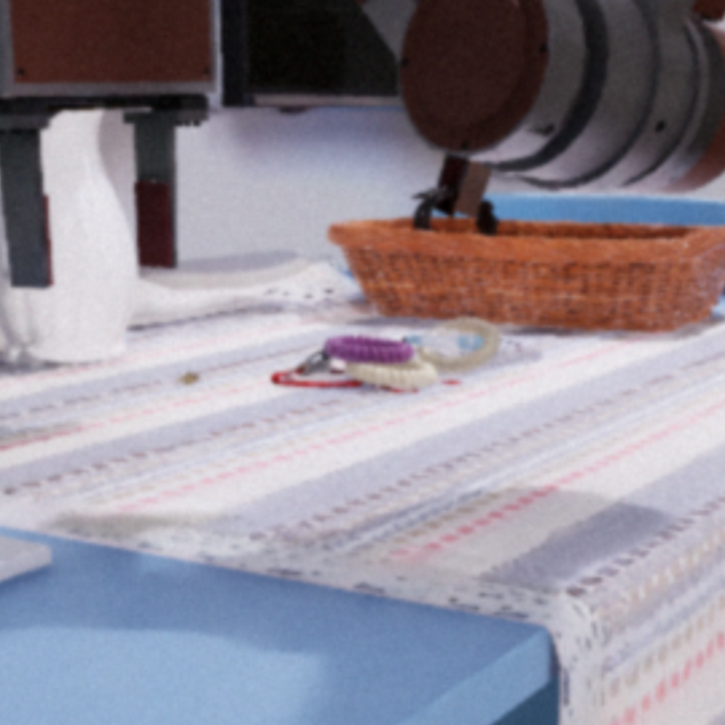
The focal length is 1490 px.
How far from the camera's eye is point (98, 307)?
0.937m

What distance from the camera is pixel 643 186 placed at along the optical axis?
62.6 cm

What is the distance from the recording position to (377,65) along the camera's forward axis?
1.307 metres

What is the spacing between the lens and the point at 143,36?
0.729 meters

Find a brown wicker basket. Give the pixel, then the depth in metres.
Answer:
(694,267), 1.081 metres

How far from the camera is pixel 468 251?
1.105 meters

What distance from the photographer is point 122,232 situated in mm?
956
